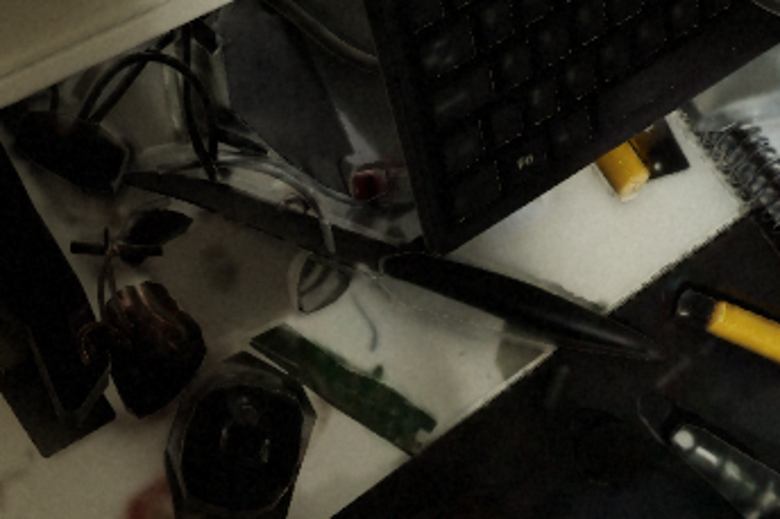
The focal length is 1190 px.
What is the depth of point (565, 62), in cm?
45.2
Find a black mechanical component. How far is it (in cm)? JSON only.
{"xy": [259, 429], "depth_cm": 43.1}
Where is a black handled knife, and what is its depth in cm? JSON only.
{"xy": [581, 329], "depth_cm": 48.1}
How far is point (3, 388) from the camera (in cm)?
44.2
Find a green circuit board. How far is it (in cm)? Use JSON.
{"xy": [375, 411], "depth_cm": 46.3}
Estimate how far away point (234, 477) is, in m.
0.43
